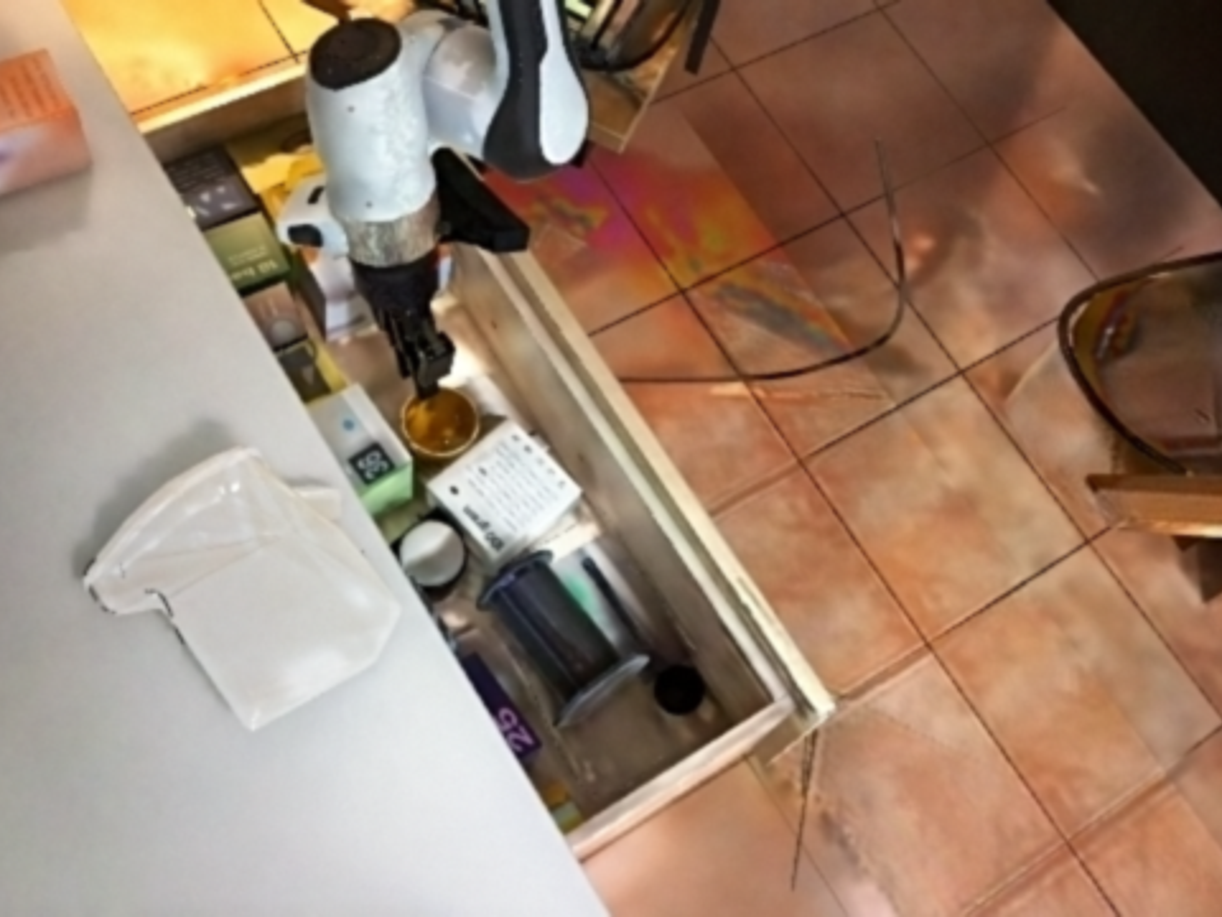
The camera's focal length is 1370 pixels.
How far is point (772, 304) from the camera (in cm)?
232.2
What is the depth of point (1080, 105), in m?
2.633
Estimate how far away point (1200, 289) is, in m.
2.204
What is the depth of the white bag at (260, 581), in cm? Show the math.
True span ≈ 20.1 cm
Opposite edges: (154, 494), (366, 668)
Span in pixels = √((366 − 154)² + (668 − 494)²) = 274 px
Distance = focal length × true span / span in pixels = 1370 × 20.1 / 274 = 100.5 cm
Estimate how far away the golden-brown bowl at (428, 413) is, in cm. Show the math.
True span ≈ 6.9 cm
Opposite edges: (407, 438), (474, 405)
Span in pixels = √((474 − 407)² + (438 − 405)²) = 75 px
Distance = focal length × true span / span in pixels = 1370 × 6.9 / 75 = 126.0 cm
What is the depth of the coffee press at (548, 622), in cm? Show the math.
True span ≈ 14.8 cm
Opposite edges: (508, 568), (607, 700)
Span in pixels = √((607 − 508)² + (700 − 568)²) = 165 px
Distance = focal length × true span / span in pixels = 1370 × 14.8 / 165 = 122.9 cm
